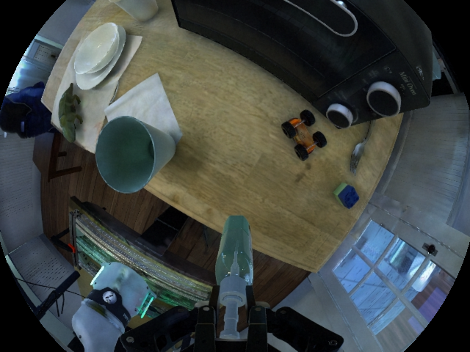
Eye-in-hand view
Is the orange toy seen at (303, 143) leftward or rightward of the gripper?
right

which way to nudge the arm for the teal cup seen at (125, 170), left or right
left

Which ways, and how much each, should the gripper shift so its fingertips land on the green bottle seen at (233, 228)? (in cm) Count right and down and forward as positive.
[0.1, -5.9, 5.9]

Give me the range from the camera to the teal cup seen at (125, 170). (in cm)
20.3

How much does the wrist need to advance for the fingertips to be even with the orange toy seen at (303, 143)? (in cm)
8.9

